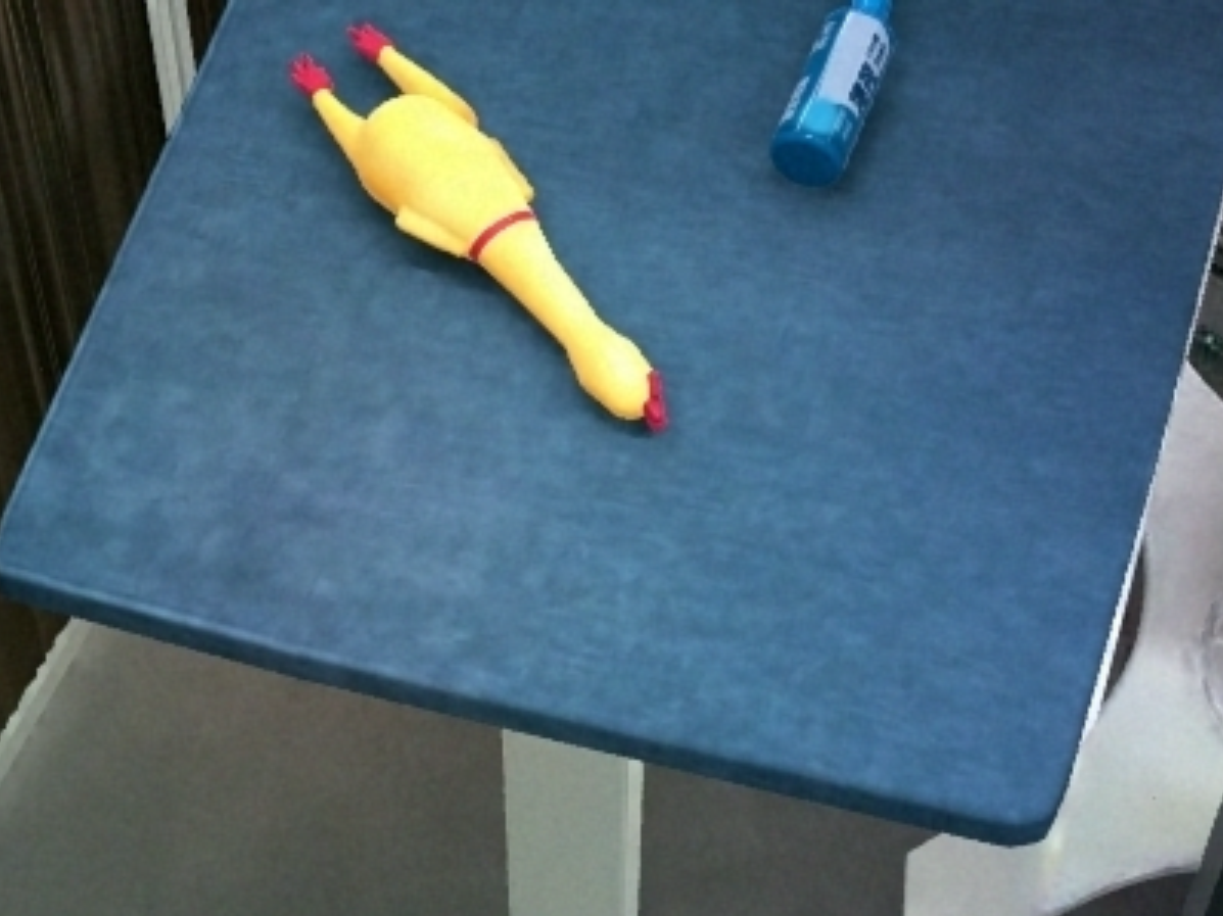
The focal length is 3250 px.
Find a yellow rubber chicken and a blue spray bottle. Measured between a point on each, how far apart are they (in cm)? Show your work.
Yellow rubber chicken: at (424, 173), depth ≈ 183.8 cm
Blue spray bottle: at (816, 99), depth ≈ 186.9 cm
Gap across the image ≈ 23.1 cm
Depth gap = 186.9 - 183.8 = 3.1 cm
Distance = sqrt(gap across the image^2 + depth gap^2) = sqrt(23.1^2 + 3.1^2) = 23.3 cm
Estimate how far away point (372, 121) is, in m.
1.863
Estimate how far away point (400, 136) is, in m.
1.848
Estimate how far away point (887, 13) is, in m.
1.925
